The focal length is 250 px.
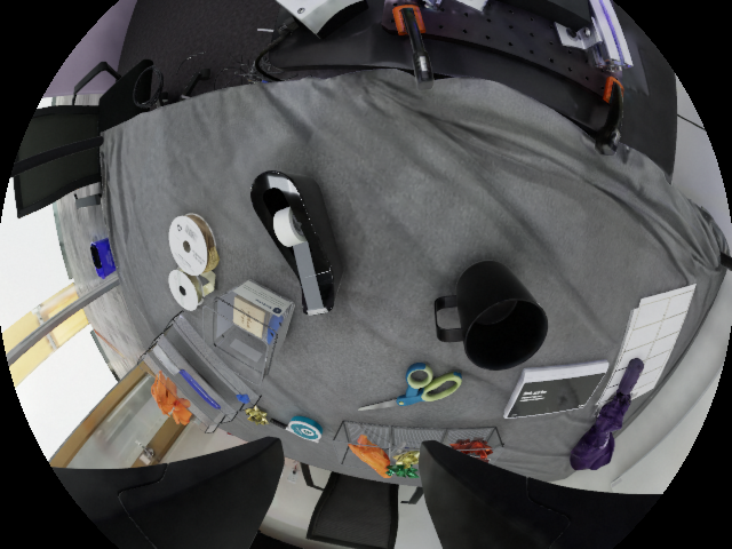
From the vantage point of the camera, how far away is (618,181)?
190 millimetres

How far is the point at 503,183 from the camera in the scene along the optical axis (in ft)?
0.785

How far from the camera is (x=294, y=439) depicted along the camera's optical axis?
21.88 inches

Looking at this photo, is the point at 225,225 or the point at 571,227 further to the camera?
the point at 225,225

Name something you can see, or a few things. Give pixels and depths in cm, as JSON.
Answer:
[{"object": "clear containers", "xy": [199, 358], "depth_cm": 46.8}, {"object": "small clear container", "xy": [269, 315], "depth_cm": 30.1}, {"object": "black tape dispenser", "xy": [307, 197], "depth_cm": 24.0}, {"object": "tape roll", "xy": [292, 232], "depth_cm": 23.9}, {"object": "white label sheets", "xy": [643, 344], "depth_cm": 26.4}, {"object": "black mug", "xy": [494, 320], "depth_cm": 27.3}]

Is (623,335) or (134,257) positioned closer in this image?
(623,335)

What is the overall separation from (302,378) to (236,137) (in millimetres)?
403

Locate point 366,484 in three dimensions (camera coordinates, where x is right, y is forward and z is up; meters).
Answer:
(0.003, 1.067, -1.154)

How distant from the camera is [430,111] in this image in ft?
0.711

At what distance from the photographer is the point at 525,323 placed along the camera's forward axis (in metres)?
0.232

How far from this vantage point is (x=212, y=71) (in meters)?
0.816

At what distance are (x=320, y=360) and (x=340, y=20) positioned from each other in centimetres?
47.6

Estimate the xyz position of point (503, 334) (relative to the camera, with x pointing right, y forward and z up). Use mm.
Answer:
(155, 253, -68)

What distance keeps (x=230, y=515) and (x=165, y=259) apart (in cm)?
51.0

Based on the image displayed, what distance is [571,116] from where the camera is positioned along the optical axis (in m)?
0.183

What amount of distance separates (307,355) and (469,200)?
0.331m

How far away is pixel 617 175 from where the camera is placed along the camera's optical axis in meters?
0.186

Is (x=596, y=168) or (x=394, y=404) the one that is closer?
(x=596, y=168)
